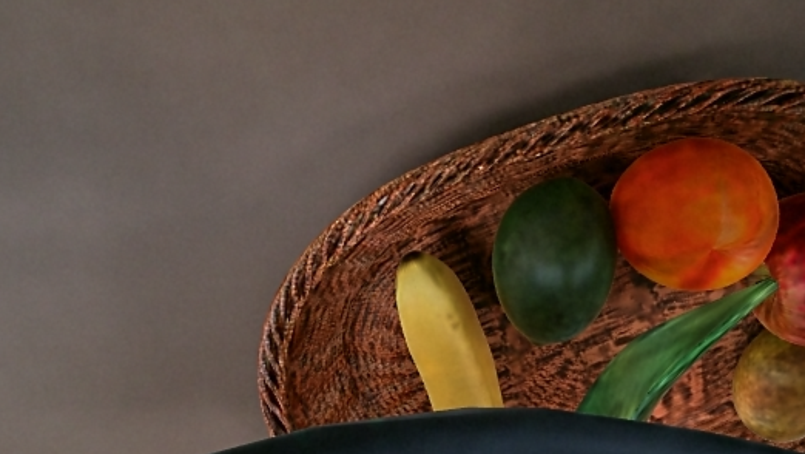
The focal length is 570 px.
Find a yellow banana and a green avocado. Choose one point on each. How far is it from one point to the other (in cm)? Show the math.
Yellow banana: at (463, 354), depth ≈ 28.3 cm
Green avocado: at (552, 277), depth ≈ 25.4 cm
Difference in the image plane ≈ 5.6 cm
Depth difference = 28.3 - 25.4 = 2.9 cm
Total distance = √(difference in the image plane² + depth difference²) = √(5.6² + 2.9²) = 6.3 cm
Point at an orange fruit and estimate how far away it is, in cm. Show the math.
Position in the image: (663, 224)
Edge pixels: (679, 139), (712, 290)
Size in pixels = √((712 - 679)² + (290 - 139)²) = 155 px
Real size ≈ 6.8 cm
Depth = focal length × real size / size in pixels = 570 × 6.8 / 155 = 25.0 cm
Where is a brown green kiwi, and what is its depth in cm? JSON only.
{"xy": [773, 385], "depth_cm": 28.9}
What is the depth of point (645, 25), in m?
0.30
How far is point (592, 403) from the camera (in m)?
0.12
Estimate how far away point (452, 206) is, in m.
0.30
